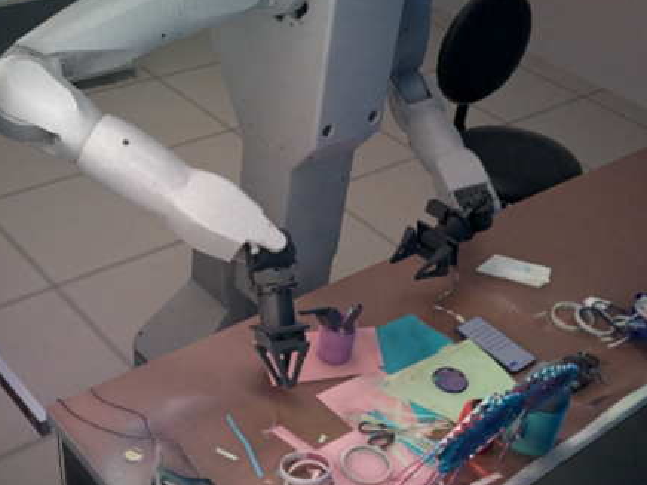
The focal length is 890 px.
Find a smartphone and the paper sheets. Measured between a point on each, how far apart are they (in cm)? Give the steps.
Smartphone: at (494, 349), depth: about 178.7 cm
Paper sheets: at (392, 337), depth: about 179.9 cm
Gap across the image: about 20.5 cm
Depth gap = 179.9 - 178.7 = 1.2 cm
Total distance = sqrt(gap across the image^2 + depth gap^2) = sqrt(20.5^2 + 1.2^2) = 20.5 cm
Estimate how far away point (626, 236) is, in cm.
216.9
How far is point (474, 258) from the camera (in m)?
2.038
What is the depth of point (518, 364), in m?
1.759
